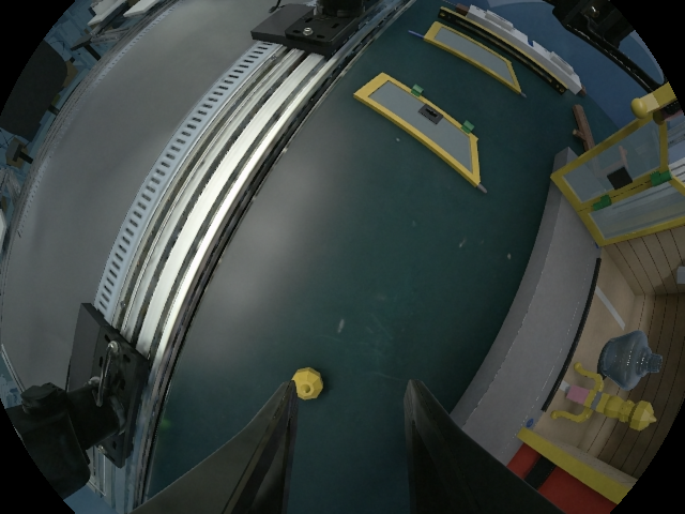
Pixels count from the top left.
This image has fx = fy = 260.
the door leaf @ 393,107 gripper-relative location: Right by 1.9 inches, up by 5.6 inches, forward by 9.0 inches
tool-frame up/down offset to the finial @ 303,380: Down by 3.0 inches
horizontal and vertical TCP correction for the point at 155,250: Left by 8.1 inches, up by 0.2 inches
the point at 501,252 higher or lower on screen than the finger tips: Higher
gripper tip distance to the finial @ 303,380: 4.3 inches
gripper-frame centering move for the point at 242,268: Left by 3.9 inches, down by 0.4 inches
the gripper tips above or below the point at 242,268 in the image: Below
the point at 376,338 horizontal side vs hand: Right
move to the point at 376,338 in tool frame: Right by 0.9 inches, down by 2.6 inches, forward by 4.3 inches
